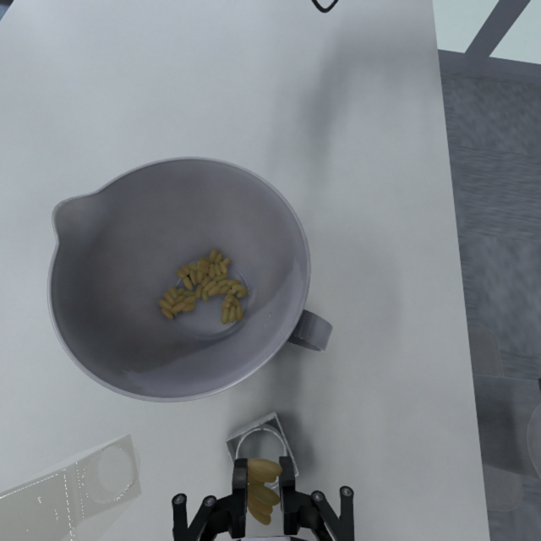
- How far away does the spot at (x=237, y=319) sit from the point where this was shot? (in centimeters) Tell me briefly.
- About 33.4 cm.
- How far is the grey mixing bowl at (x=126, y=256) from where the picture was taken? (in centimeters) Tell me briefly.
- It's roughly 29.9 cm from the lens.
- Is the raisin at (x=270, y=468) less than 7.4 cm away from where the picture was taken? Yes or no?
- No
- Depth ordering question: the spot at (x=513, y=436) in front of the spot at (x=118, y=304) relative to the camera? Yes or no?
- No
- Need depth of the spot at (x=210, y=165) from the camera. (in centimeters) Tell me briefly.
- It's about 26.0 cm away.
